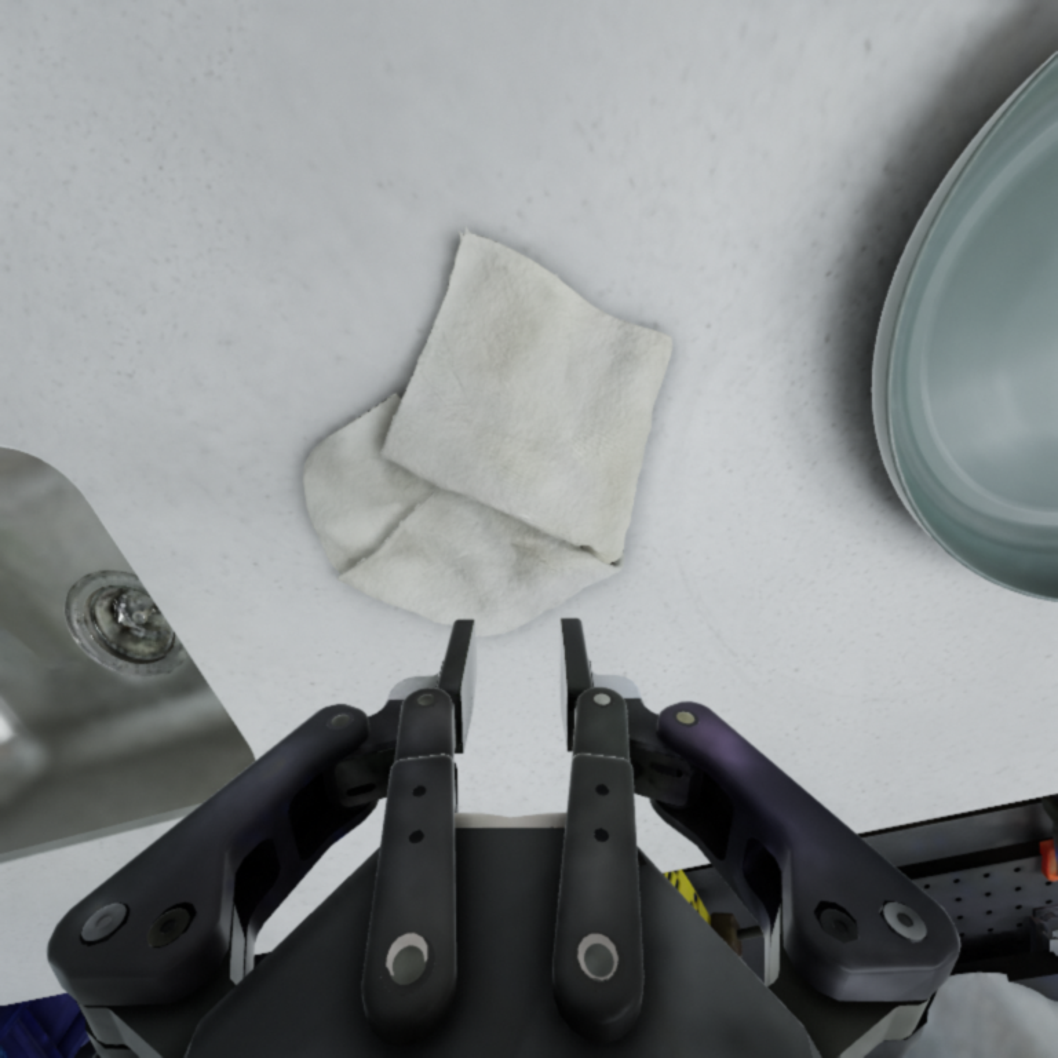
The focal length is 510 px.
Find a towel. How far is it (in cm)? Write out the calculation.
Location: (506, 389)
Endpoints: (410, 611), (583, 298)
Apparent span = √((583 - 410)² + (611 - 298)²) = 358 px
Real span ≈ 18.4 cm
Distance = focal length · real span / apparent span = 510 · 18.4 / 358 = 26.2 cm
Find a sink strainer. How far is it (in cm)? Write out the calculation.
Location: (130, 623)
Endpoints: (106, 587), (152, 656)
Apparent span = √((152 - 106)² + (656 - 587)²) = 83 px
Real span ≈ 7.8 cm
Distance = focal length · real span / apparent span = 510 · 7.8 / 83 = 47.9 cm
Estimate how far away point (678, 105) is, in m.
0.210
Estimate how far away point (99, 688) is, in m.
0.508
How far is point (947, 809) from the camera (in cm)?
33.6
